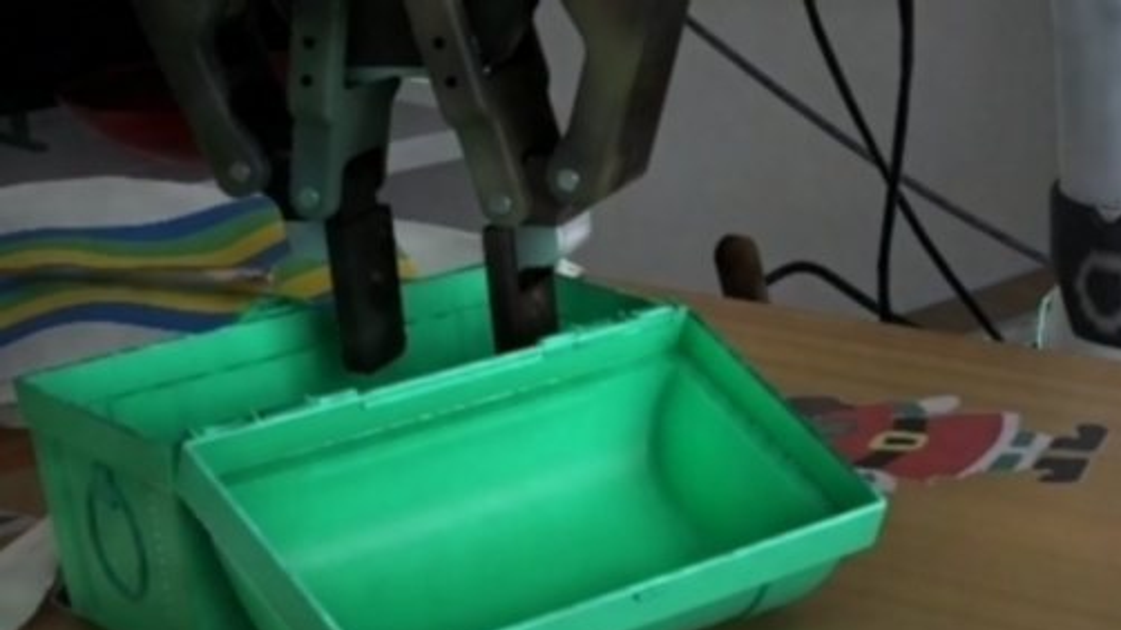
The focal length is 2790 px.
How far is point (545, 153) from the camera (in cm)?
64.0
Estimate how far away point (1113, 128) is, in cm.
107.7
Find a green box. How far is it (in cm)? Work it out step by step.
Location: (436, 468)
Opposite edges: (71, 603), (765, 379)
Size in pixels = √((765 - 71)² + (603 - 379)²) = 729 px
Real size ≈ 16.9 cm
Depth = focal length · real size / size in pixels = 2790 · 16.9 / 729 = 64.7 cm
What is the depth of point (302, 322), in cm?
68.2
